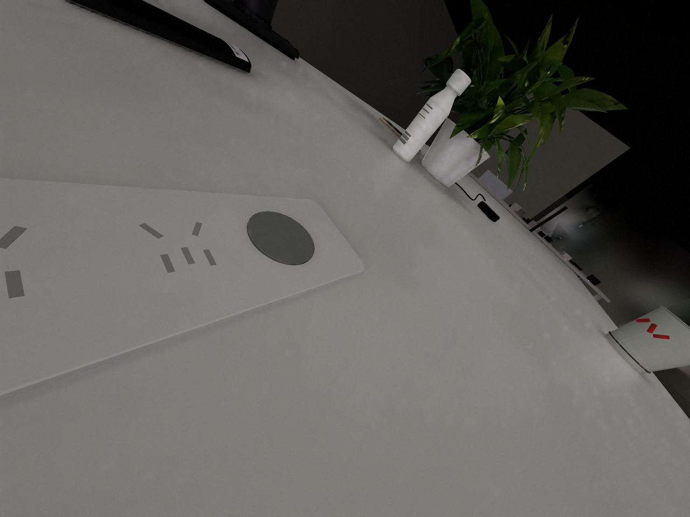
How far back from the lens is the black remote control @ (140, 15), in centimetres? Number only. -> 16.8
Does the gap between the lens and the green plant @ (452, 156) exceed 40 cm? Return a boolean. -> True
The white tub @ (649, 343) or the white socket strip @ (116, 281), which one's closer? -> white socket strip
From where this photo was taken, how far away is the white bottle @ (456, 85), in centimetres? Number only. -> 41.6
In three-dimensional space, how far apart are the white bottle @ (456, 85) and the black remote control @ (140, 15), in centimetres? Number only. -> 44.7
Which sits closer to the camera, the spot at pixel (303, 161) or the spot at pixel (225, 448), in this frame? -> spot at pixel (225, 448)
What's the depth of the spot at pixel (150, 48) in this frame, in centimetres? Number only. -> 16.5
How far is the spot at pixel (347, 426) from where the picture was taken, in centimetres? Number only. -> 7.7
